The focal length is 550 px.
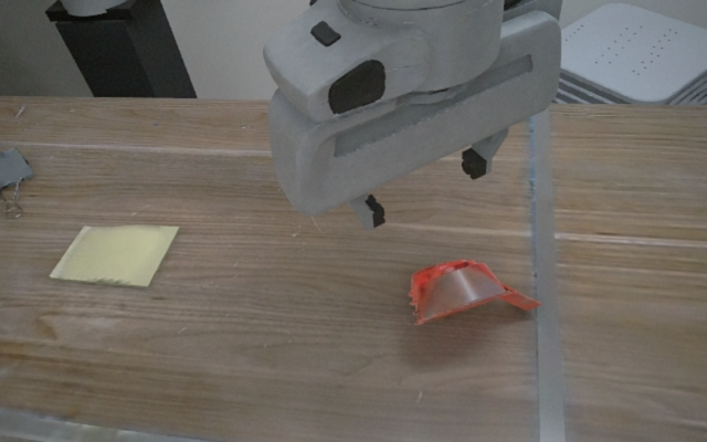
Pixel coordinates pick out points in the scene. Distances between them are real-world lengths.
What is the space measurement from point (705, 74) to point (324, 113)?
1.208m

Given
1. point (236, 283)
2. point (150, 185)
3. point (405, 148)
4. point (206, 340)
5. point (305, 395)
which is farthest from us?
point (150, 185)

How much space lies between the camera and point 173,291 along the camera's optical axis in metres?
0.537

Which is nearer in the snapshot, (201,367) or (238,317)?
(201,367)

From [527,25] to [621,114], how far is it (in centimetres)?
38.1

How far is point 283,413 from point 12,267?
1.170 feet

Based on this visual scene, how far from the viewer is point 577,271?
0.499m

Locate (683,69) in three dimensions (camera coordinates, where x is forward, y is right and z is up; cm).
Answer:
(114.2, 69.1, 31.8)

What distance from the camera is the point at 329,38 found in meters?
0.275

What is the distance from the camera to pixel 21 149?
732 millimetres

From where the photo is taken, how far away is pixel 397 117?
12.65 inches

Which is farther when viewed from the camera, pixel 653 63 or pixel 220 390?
pixel 653 63

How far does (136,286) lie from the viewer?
545 mm

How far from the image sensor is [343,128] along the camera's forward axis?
11.47 inches

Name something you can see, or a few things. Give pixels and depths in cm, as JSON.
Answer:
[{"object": "grey binder clip", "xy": [9, 159], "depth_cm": 67.8}]

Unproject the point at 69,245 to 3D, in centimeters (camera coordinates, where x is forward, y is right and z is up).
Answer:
(59.7, -31.1, -2.7)

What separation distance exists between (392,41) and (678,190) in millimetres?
429

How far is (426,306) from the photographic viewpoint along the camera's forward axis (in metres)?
0.427
